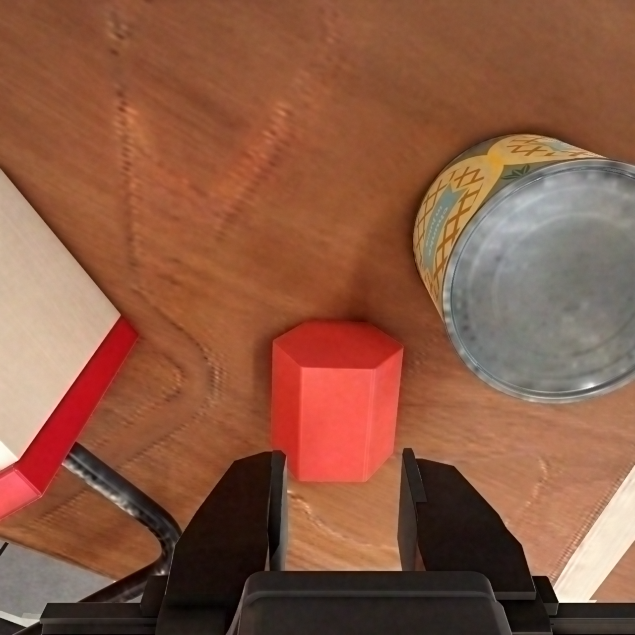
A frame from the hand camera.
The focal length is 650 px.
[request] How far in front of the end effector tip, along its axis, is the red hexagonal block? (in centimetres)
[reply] 5 centimetres
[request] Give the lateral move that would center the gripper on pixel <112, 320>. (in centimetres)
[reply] left 7 centimetres
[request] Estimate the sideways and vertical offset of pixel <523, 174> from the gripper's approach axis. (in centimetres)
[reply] right 4 centimetres, up 6 centimetres
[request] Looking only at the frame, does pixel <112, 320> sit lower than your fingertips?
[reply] no
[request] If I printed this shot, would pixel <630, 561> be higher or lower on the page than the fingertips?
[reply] lower
